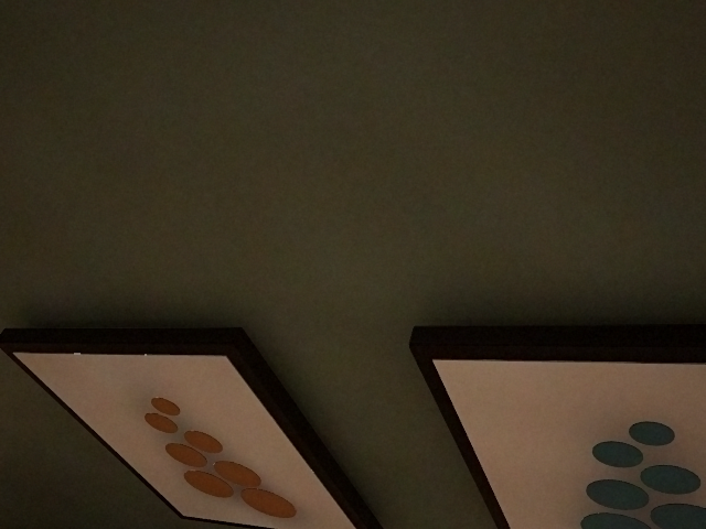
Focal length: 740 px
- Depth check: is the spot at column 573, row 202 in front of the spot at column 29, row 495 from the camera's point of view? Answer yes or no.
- yes
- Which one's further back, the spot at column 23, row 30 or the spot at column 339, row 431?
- The spot at column 339, row 431 lies farther out.
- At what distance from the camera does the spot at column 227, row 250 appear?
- Roughly 72.8 cm from the viewpoint.
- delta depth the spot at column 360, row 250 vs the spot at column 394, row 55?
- Just about 16.1 cm.
